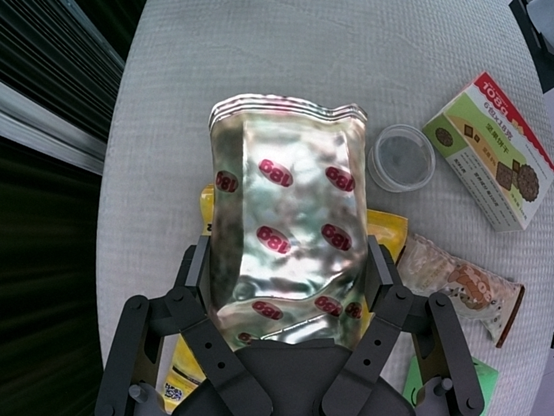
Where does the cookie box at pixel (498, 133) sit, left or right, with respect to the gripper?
right
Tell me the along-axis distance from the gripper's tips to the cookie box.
about 107 mm
